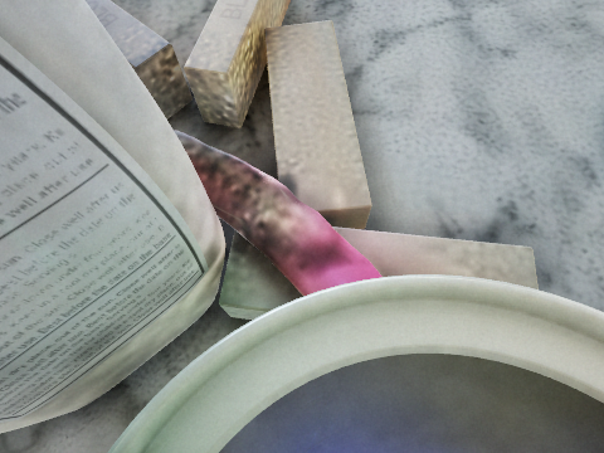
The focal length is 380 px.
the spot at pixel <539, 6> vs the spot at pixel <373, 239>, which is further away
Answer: the spot at pixel <539, 6>
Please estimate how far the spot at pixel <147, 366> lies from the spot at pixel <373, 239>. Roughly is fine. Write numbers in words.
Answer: seven centimetres
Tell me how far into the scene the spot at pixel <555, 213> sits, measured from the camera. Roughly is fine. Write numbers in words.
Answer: twelve centimetres
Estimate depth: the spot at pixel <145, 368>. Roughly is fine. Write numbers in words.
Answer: ten centimetres
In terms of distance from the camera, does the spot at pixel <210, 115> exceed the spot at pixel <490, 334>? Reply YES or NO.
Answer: YES
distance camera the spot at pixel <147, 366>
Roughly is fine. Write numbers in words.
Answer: ten centimetres
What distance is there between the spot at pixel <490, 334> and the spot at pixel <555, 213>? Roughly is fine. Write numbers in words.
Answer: nine centimetres
